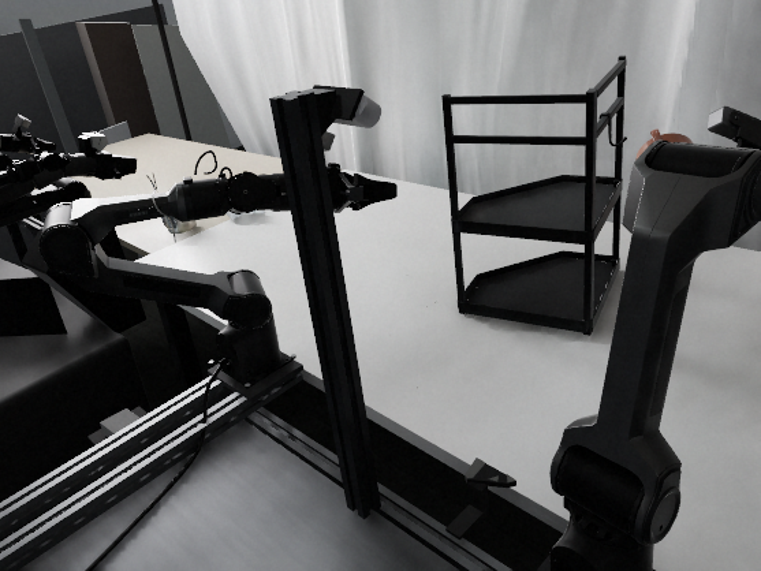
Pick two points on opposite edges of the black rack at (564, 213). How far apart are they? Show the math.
Actual span: about 29.1 cm
Edges: (449, 195), (621, 195)
Span in pixels = 621 - 449 = 172 px
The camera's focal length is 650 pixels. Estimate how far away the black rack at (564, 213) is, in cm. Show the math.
Depth = focal length * actual span / span in pixels = 650 * 29.1 / 172 = 110.0 cm
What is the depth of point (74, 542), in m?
0.827
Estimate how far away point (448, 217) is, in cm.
152.4
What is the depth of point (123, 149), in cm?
267.7
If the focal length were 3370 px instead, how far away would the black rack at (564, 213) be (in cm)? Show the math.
Depth = focal length * actual span / span in pixels = 3370 * 29.1 / 172 = 570.2 cm
